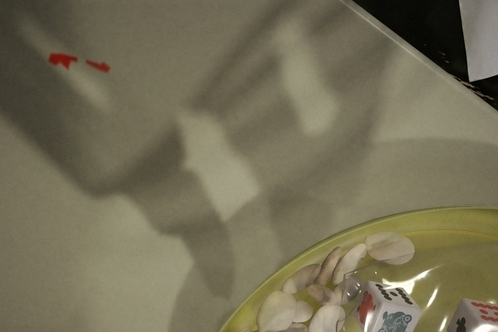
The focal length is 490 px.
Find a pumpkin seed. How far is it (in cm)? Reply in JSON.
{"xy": [269, 318], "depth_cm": 18.3}
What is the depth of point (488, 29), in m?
0.840
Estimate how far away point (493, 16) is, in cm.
83.3
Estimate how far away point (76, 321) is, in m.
0.192
